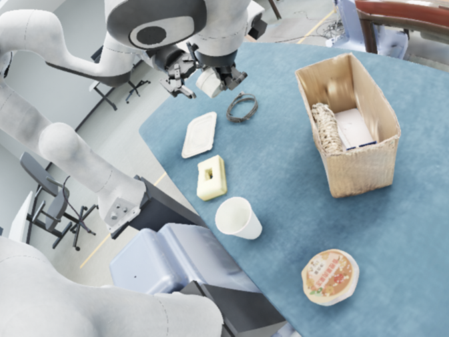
The true width of the white paper cup near (x=235, y=209) is 70 mm.
The yellow foam block near (x=211, y=188) measures 75 mm across.
The black cable near (x=231, y=105) and the orange jelly cup near (x=341, y=271) are 605 mm apart.
The camera sees the cardboard box near (x=344, y=84) at a depth of 427 mm.
